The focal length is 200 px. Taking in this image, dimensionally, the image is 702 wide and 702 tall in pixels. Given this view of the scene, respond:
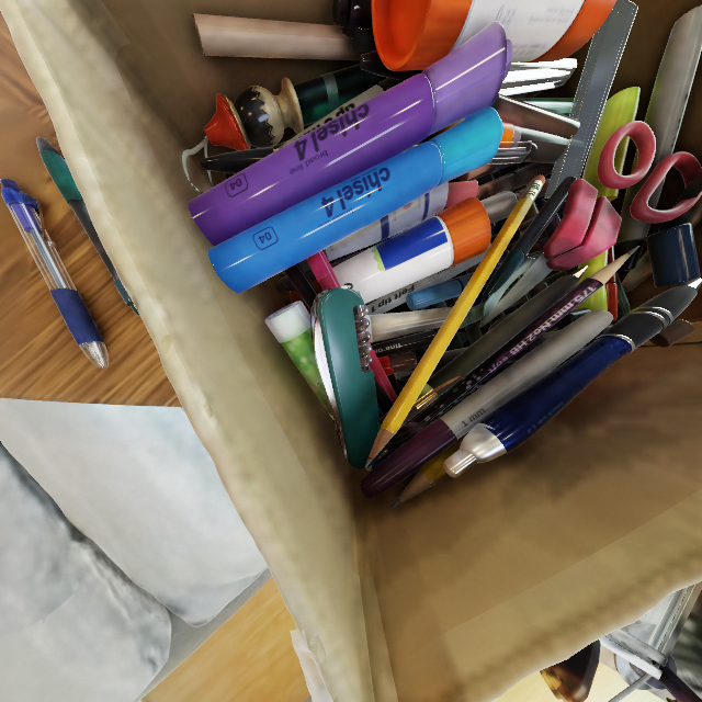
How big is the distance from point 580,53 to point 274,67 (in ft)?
0.56

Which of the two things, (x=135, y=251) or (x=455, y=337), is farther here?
(x=455, y=337)

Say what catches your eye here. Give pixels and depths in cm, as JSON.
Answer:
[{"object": "purple marker", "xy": [294, 180], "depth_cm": 7.1}, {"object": "ballpoint", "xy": [621, 337], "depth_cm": 8.3}, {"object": "blue marker", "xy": [372, 188], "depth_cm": 7.3}, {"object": "yellow pencil", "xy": [433, 358], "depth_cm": 8.3}]

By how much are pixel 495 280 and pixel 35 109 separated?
1.077ft

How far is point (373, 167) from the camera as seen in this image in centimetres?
7.5

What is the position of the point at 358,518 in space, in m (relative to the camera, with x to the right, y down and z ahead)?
(0.003, 0.071, 0.087)

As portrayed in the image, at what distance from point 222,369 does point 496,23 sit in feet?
0.42

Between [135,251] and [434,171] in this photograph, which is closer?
[135,251]

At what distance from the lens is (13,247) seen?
0.14 meters

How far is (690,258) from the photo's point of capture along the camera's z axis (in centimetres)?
10.2

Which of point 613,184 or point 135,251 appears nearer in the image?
point 135,251

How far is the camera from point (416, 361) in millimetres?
108

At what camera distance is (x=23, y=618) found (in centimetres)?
32.1

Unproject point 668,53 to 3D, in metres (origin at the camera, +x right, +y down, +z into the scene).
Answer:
(0.141, -0.132, 0.091)

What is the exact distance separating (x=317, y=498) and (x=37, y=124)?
0.999ft

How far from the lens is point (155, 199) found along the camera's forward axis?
5.7 centimetres

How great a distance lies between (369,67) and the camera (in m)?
0.07

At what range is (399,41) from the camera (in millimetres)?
68
